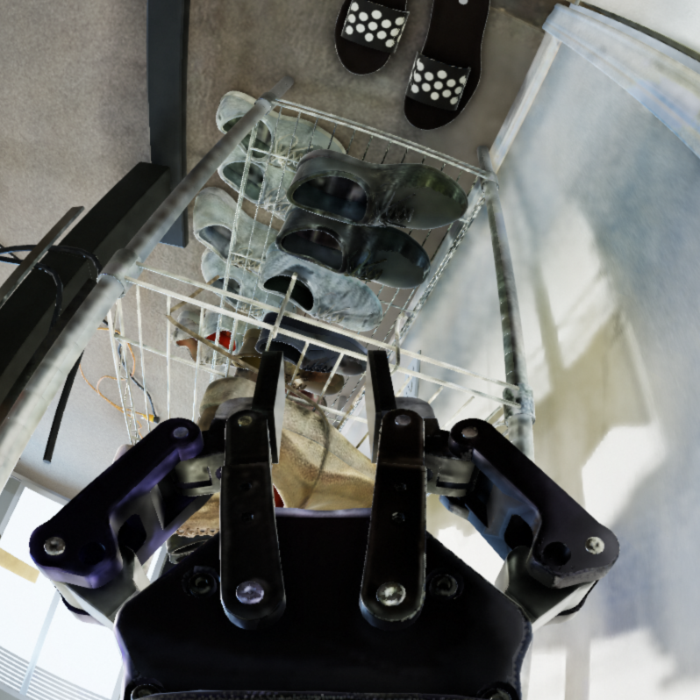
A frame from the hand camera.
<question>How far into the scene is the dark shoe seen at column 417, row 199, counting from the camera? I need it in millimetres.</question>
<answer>In this image, the depth of the dark shoe seen at column 417, row 199 is roughly 642 millimeters.</answer>
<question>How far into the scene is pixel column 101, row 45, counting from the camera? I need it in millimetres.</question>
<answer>In this image, the depth of pixel column 101, row 45 is roughly 671 millimeters.</answer>
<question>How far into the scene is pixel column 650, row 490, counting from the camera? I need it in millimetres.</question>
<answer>In this image, the depth of pixel column 650, row 490 is roughly 248 millimeters.</answer>
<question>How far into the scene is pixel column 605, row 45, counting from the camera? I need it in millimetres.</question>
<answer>In this image, the depth of pixel column 605, row 45 is roughly 383 millimeters.</answer>
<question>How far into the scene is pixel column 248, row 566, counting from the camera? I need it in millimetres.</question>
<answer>In this image, the depth of pixel column 248, row 566 is roughly 80 millimeters.</answer>
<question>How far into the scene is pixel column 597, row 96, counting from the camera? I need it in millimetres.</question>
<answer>In this image, the depth of pixel column 597, row 96 is roughly 422 millimeters.</answer>
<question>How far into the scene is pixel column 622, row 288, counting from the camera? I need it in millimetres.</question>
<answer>Along the camera's viewing axis, pixel column 622, row 288 is 338 millimeters out.</answer>
